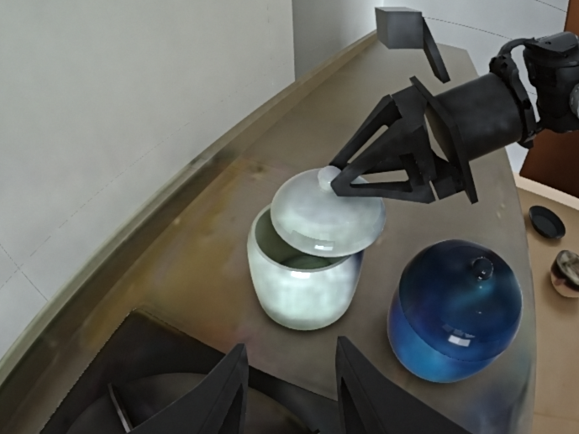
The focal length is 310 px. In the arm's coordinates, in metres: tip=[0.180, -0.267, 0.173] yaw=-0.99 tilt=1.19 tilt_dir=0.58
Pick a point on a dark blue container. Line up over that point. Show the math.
Dark blue container: pixel (415, 359)
Where the gripper would land: (294, 422)
Offset right in the picture: about 0.110 m
Offset up in the picture: about 0.049 m
Picture right, in the arm's axes = (cos(yaw), sin(yaw)) = (cos(-0.99), sin(-0.99)) = (0.549, -0.836)
Picture up, in the arm's axes = (-sin(yaw), cos(yaw)) = (0.836, 0.549)
Move = offset right * picture right + offset up * picture up = 0.110 * (0.549, -0.836) + 0.049 * (0.836, 0.549) = (0.101, -0.065) m
New position = tip + move = (0.180, -0.267) + (0.101, -0.065) = (0.281, -0.332) m
Length of the move = sqrt(0.101^2 + (-0.065)^2) = 0.120 m
Lined up before the move (within 0.02 m)? 0.120 >= 0.02, so no
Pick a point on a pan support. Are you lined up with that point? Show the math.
Pan support: pixel (265, 430)
Where the gripper would land: (294, 422)
Offset right in the picture: about -0.023 m
Offset up in the picture: about -0.006 m
Picture right, in the arm's axes = (cos(yaw), sin(yaw)) = (cos(-0.99), sin(-0.99)) = (0.549, -0.836)
Picture up, in the arm's axes = (-sin(yaw), cos(yaw)) = (0.836, 0.549)
Move = offset right * picture right + offset up * picture up = -0.023 * (0.549, -0.836) + (-0.006) * (0.836, 0.549) = (-0.018, 0.016) m
New position = tip + move = (0.180, -0.267) + (-0.018, 0.016) = (0.162, -0.251) m
Length of the move = sqrt((-0.018)^2 + 0.016^2) = 0.024 m
Lined up (within 0.02 m)? 0.024 >= 0.02, so no
